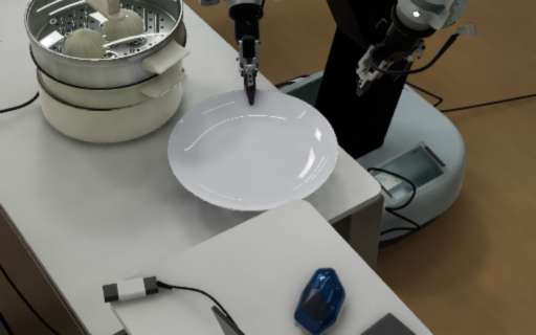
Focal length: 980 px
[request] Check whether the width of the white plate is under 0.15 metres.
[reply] no
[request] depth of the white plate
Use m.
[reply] Its depth is about 1.8 metres.
